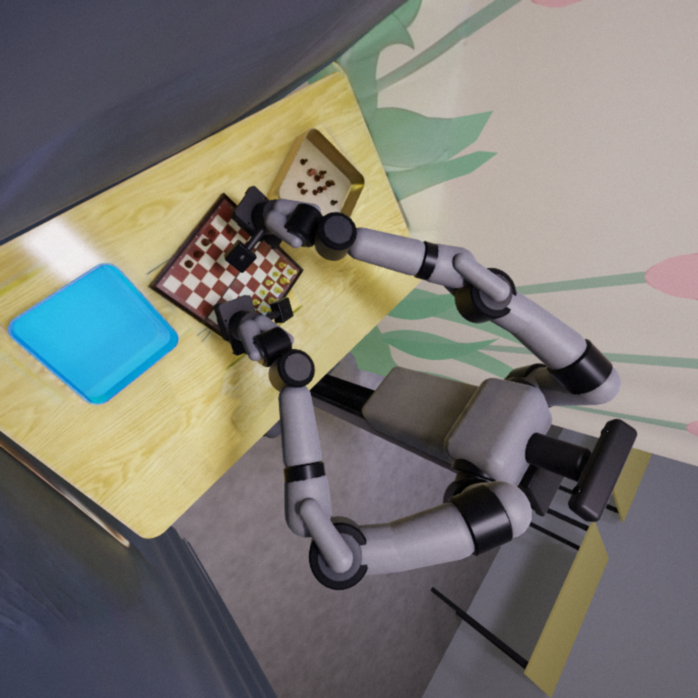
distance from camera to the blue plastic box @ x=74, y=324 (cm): 67.4
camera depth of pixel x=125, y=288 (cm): 71.3
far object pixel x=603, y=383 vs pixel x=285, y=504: pixel x=603, y=383
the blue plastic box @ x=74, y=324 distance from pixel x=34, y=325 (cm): 5.5
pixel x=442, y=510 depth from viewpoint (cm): 59.3
